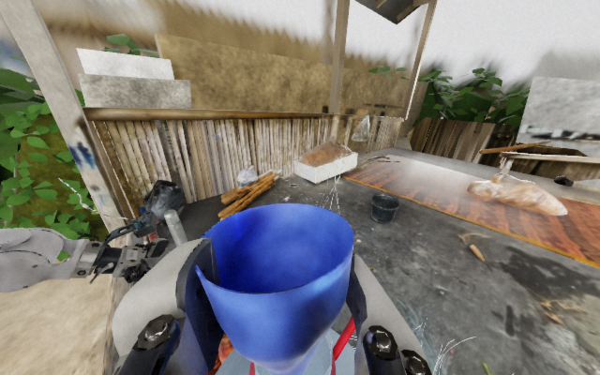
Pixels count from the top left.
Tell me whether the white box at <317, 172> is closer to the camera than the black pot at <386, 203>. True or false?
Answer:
false
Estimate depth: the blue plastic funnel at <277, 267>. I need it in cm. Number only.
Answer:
12.9
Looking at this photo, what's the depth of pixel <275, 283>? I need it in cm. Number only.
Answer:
12.8
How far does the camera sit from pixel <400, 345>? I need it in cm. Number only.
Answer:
6.1
